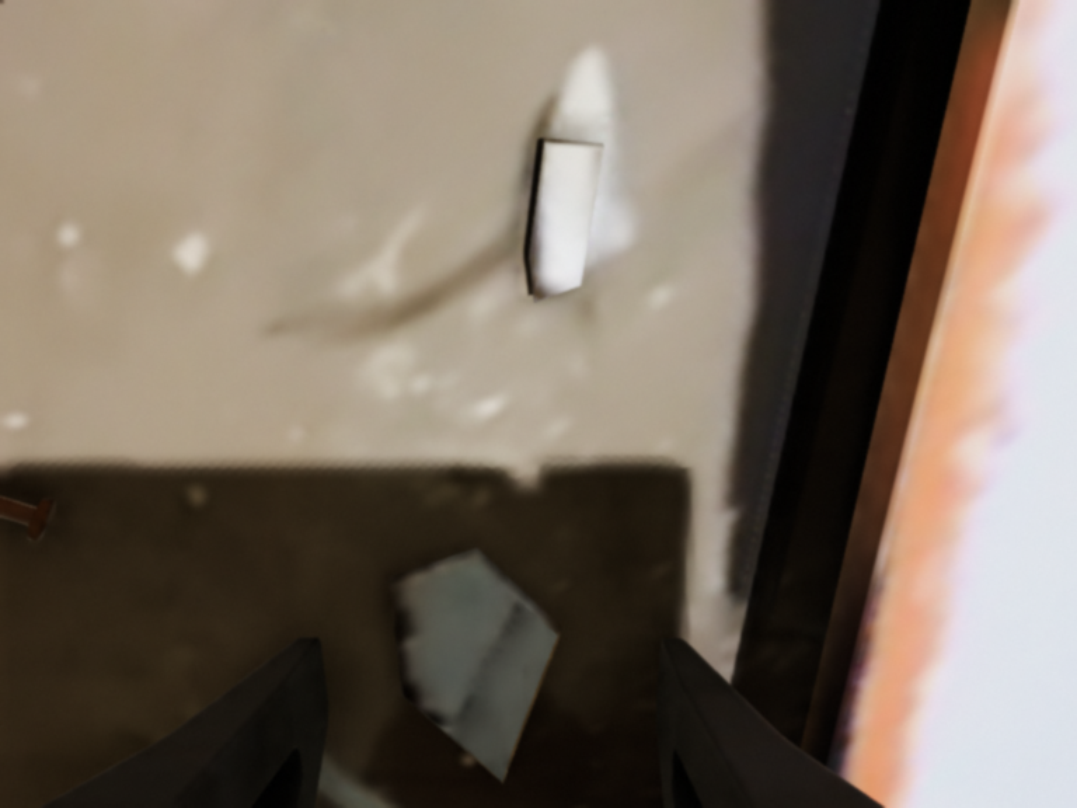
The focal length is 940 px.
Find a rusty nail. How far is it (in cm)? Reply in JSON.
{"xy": [23, 514], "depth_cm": 12.4}
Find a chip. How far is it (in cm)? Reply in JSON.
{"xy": [492, 638], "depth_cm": 13.5}
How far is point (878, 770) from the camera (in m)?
0.12
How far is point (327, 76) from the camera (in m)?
0.10
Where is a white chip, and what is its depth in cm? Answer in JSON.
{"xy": [556, 250], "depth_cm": 11.0}
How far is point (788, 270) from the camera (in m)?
0.12
